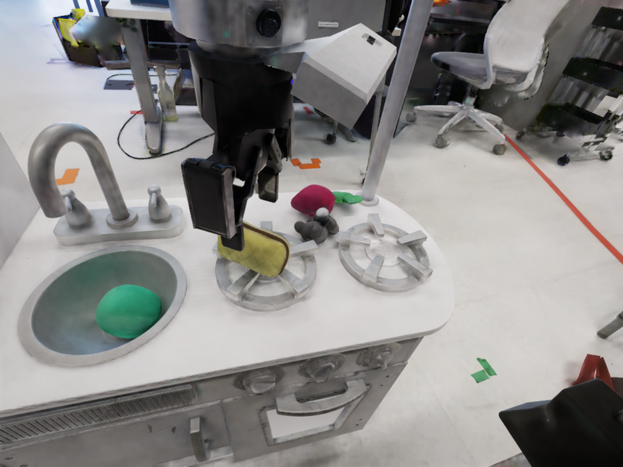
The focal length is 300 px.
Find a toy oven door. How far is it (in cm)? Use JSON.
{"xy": [313, 413], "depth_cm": 38.9}
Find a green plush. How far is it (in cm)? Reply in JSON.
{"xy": [131, 309], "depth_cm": 34.9}
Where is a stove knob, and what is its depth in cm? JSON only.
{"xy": [264, 380], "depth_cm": 33.8}
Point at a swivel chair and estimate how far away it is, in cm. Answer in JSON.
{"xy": [507, 47], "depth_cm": 161.9}
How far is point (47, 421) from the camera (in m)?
0.291
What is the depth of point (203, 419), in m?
0.390
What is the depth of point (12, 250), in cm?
38.5
